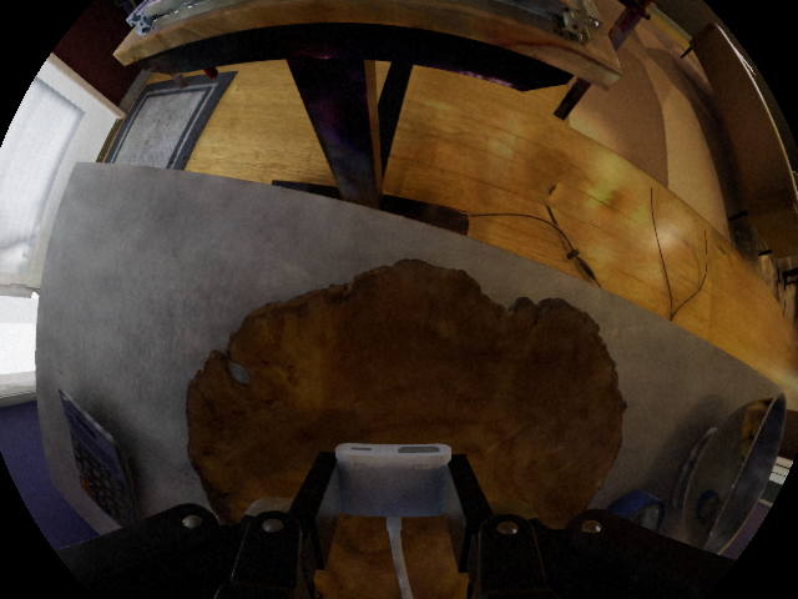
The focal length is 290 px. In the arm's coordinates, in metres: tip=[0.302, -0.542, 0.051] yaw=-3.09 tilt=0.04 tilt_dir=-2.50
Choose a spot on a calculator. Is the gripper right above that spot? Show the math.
Calculator: at (101, 446)
Going straight down, the gripper lands at: (391, 422)
Offset right in the image ≈ -0.241 m
Offset up in the image ≈ -0.057 m
Image right, in the arm's axes = (cos(yaw), sin(yaw)) = (cos(-3.09), sin(-3.09)) = (-0.999, -0.052)
Image up, in the arm's axes = (-sin(yaw), cos(yaw)) = (0.052, -0.999)
Move = offset right * image right + offset up * image up = -0.241 * (-0.999, -0.052) + (-0.057) * (0.052, -0.999) = (0.238, 0.069) m
New position = tip + move = (0.302, -0.542) + (0.238, 0.069) = (0.540, -0.473) m
Length of the move = sqrt(0.238^2 + 0.069^2) = 0.248 m
Lined up (within 0.02 m)? 0.248 >= 0.02, so no
